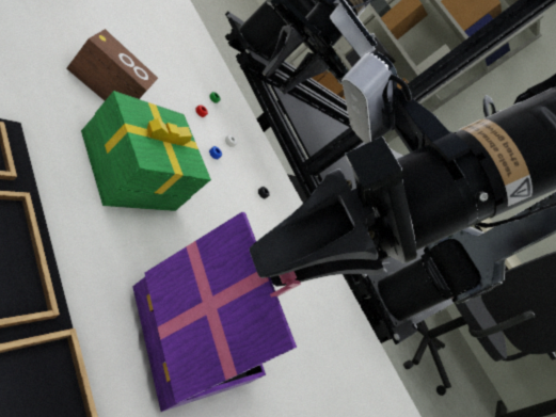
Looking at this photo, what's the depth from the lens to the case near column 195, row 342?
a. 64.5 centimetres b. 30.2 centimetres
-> b
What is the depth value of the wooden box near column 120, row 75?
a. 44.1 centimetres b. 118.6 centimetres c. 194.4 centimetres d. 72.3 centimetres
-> a
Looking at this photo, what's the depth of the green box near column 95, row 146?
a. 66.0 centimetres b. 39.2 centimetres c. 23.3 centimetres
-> b
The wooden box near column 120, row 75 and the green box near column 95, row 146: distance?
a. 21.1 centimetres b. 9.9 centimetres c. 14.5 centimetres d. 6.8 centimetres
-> b
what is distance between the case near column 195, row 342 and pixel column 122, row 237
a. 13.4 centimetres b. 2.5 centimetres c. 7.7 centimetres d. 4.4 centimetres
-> a
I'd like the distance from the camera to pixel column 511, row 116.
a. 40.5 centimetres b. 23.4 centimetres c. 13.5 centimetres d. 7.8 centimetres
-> b
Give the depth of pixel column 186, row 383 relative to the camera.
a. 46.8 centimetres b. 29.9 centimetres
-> b
